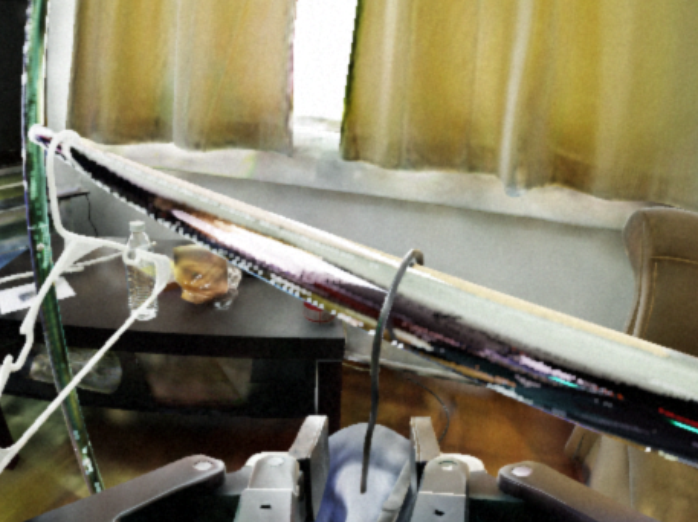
How far does the metal clothes rack at pixel (550, 356) lie from the point of view of this shot?
a) 1 inch
b) 2 inches
c) 4 inches
d) 7 inches
c
Now find how far the yellow curtain at pixel (610, 64) is from the point at (630, 48). Use inches.
3 inches.
What's nearer the camera in this picture, the point at (630, 48) or the point at (613, 365)?
a) the point at (613, 365)
b) the point at (630, 48)
a
The point at (613, 365) is how far from the point at (92, 269)?
a) 34 inches
b) 72 inches
c) 50 inches
c
What's the z-distance of the yellow curtain at pixel (610, 64) from the camera?
a) 39 inches
b) 26 inches
a
What's the distance to the point at (92, 269) from the camera position?
a) 96 inches
b) 45 inches
b
